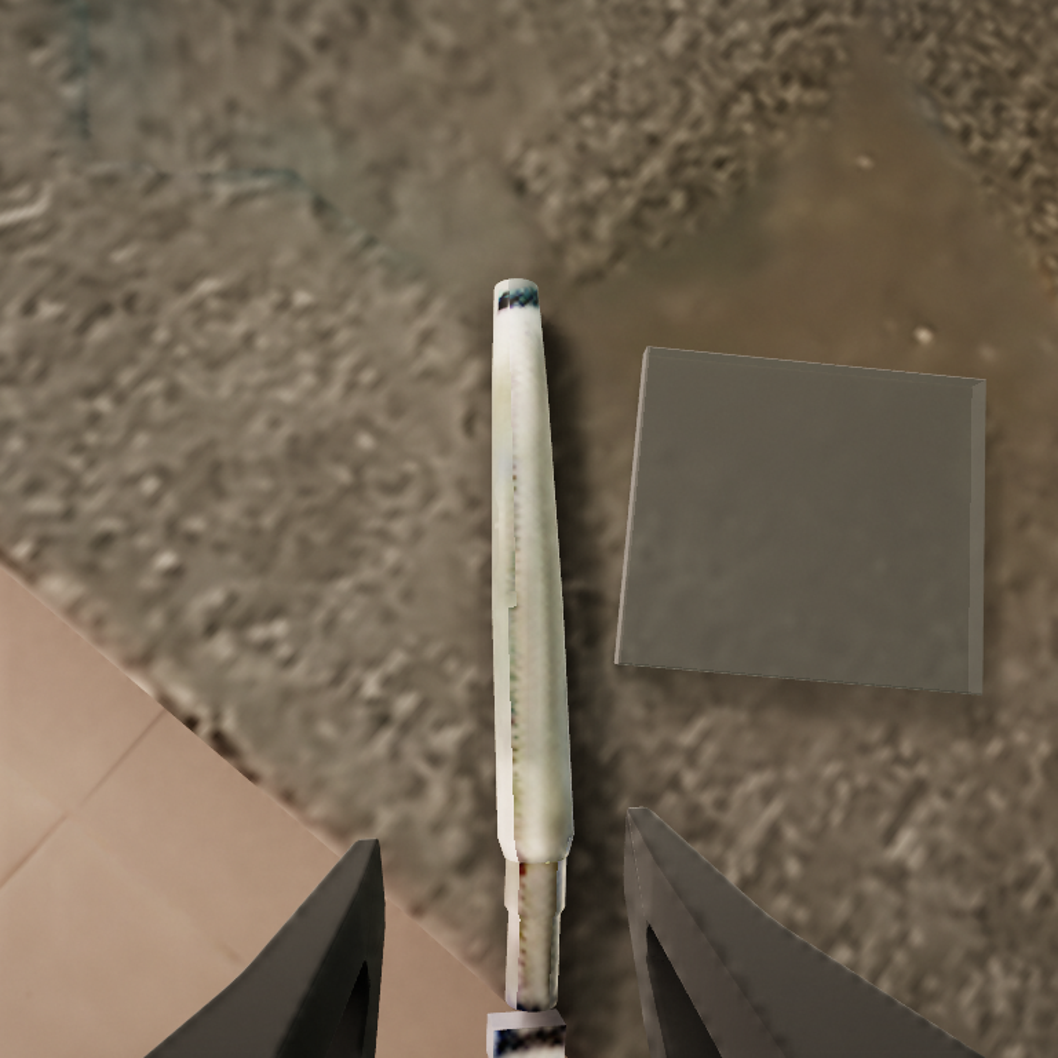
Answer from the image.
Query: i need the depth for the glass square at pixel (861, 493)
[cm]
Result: About 14.5 centimeters.
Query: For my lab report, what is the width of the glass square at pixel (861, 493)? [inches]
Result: 2.7 inches or so.
